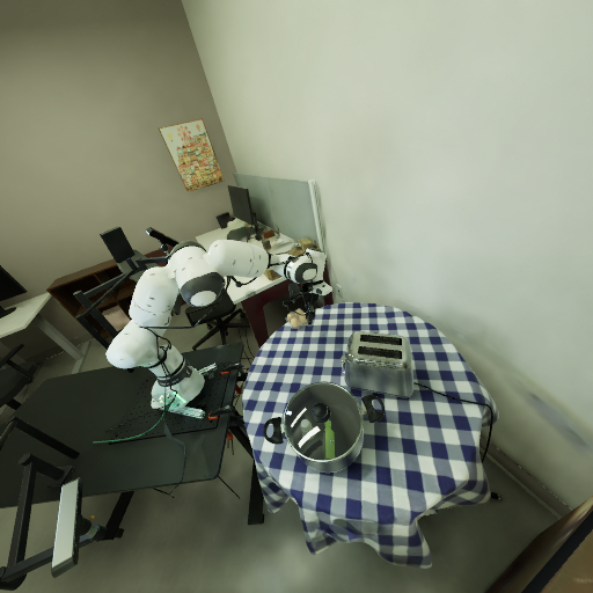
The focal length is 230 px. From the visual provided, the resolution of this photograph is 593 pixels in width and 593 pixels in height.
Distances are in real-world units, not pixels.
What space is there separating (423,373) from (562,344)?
1.360 ft

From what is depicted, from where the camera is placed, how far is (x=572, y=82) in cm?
51.5

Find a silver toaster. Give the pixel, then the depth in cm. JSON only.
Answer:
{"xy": [383, 368], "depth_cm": 76.1}

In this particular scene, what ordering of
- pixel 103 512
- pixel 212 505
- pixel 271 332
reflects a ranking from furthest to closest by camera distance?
1. pixel 271 332
2. pixel 103 512
3. pixel 212 505

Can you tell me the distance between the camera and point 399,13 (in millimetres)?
738

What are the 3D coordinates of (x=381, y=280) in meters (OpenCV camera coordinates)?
(0.507, -0.093, 1.392)

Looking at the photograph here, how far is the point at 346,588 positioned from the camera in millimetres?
986

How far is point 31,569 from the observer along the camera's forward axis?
53.6cm

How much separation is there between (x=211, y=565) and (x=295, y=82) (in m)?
2.517

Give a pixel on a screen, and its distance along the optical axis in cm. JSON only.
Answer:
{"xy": [243, 211], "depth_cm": 244.1}

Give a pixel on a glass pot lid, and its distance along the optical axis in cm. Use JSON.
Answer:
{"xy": [334, 419], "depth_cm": 69.8}

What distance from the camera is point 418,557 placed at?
25.02 inches

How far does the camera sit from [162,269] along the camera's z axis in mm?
661

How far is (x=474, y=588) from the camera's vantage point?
0.920 m

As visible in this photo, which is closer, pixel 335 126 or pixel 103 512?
pixel 335 126

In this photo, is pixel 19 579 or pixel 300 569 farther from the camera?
pixel 300 569

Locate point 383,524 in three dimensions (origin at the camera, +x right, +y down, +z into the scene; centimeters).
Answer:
(22.4, 58.4, 60.0)

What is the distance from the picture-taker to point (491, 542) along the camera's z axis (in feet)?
3.290

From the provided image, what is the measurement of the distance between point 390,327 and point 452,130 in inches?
30.37

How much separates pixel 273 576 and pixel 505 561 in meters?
0.980
